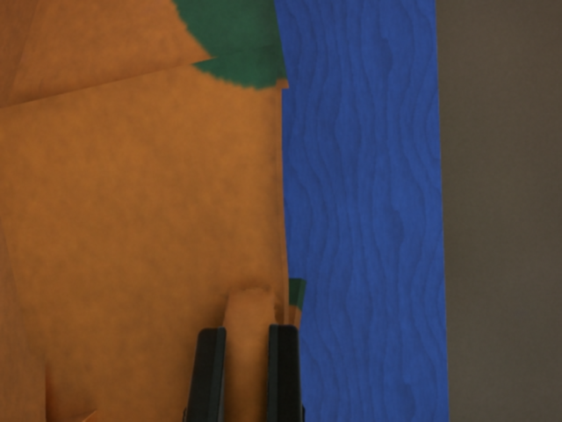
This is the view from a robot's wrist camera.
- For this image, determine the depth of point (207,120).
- It's roughly 5.8 inches from the lens.
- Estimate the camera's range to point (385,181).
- I'd say 9.3 inches.
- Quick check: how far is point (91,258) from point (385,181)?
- My estimate is 4.8 inches.
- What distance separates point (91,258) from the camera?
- 5.9 inches.
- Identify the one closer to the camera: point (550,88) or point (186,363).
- Point (186,363), by the look of it.
